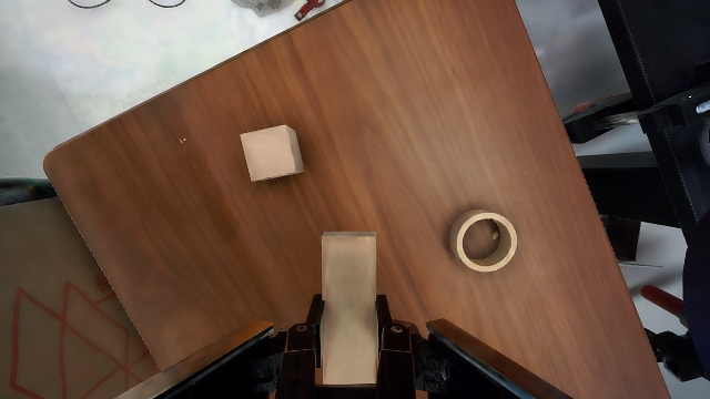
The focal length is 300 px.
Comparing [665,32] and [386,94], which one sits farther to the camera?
[665,32]

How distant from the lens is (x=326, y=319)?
0.166 m

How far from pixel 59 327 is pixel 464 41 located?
0.323 metres

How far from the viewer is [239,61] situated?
0.669ft

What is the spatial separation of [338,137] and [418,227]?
8.5cm

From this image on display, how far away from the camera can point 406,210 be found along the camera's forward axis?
0.215 meters

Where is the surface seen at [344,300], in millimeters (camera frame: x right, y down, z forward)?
(-6, 55, 165)

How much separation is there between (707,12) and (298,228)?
1.152 ft

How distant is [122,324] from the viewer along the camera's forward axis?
0.752ft

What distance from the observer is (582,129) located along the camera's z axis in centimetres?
28.7

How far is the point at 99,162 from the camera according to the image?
21.0 centimetres

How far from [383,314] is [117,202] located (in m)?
0.199

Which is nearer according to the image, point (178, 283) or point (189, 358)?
point (189, 358)

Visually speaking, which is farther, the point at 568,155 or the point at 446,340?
the point at 568,155

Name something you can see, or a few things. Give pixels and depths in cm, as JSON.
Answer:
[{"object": "small wooden cube", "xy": [267, 152], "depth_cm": 18.1}, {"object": "light wooden ring", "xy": [455, 235], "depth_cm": 20.5}]

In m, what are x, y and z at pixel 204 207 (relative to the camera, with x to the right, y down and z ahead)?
(-0.106, 0.006, 0.214)

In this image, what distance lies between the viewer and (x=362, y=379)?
0.169 m

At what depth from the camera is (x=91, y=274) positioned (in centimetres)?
22.3
